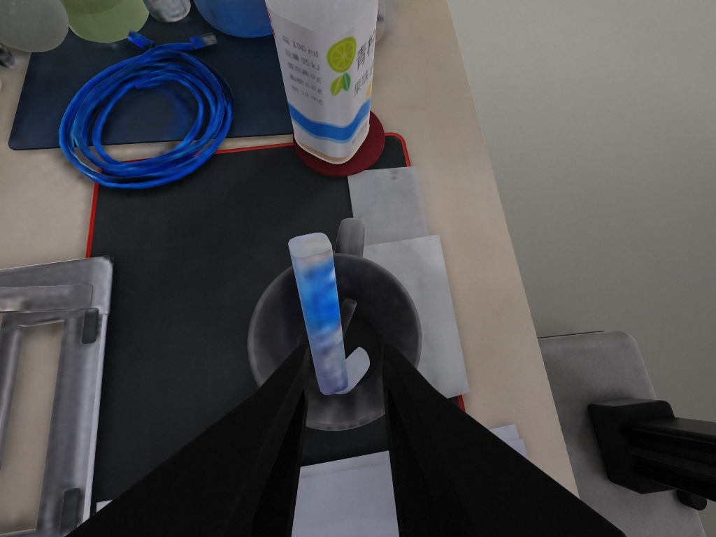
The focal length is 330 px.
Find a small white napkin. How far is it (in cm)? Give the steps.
Location: (387, 215)
Opposite edges: (352, 210), (422, 199)
Size in pixels = √((422 − 352)² + (210 − 199)²) = 71 px
Actual size ≈ 6.4 cm
Distance from the camera = focal length × actual size / size in pixels = 330 × 6.4 / 71 = 29.7 cm
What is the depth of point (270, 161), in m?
0.305
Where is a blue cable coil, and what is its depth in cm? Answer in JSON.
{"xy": [75, 112], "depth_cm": 30.8}
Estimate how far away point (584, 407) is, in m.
0.757
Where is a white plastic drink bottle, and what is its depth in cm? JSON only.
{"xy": [334, 123], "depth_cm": 24.8}
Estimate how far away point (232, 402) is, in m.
0.241
